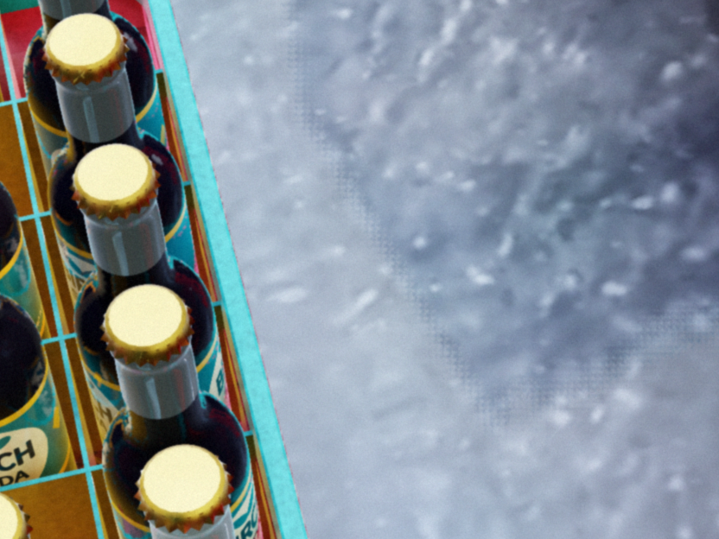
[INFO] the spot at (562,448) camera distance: 1.59 m.
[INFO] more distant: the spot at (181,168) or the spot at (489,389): The spot at (489,389).
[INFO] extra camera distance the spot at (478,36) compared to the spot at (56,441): 0.84 m.
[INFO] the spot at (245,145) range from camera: 1.75 m.
